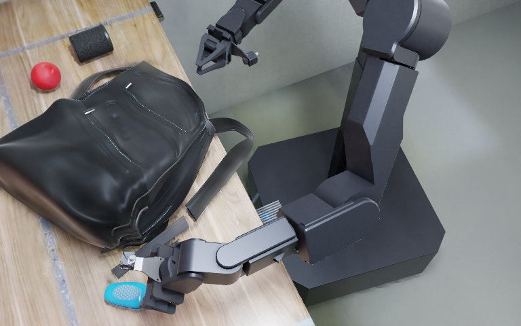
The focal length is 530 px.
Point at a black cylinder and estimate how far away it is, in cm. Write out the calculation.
Position in the image: (85, 46)
Edge pixels: (74, 50), (109, 36)
Size in pixels = √((109 − 74)² + (50 − 36)²) = 38 px
Physical size ≈ 10.1 cm
Distance = focal length × physical size / size in pixels = 530 × 10.1 / 38 = 140.9 cm
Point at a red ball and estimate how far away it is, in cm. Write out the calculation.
Position in the image: (45, 75)
Edge pixels: (45, 61), (45, 90)
Size in pixels = 90 − 61 = 29 px
Physical size ≈ 7.4 cm
Distance = focal length × physical size / size in pixels = 530 × 7.4 / 29 = 135.2 cm
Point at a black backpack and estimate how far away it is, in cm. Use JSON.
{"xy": [106, 193], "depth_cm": 111.7}
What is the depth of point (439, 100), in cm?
254.7
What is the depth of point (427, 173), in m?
2.32
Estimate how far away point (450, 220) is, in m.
2.20
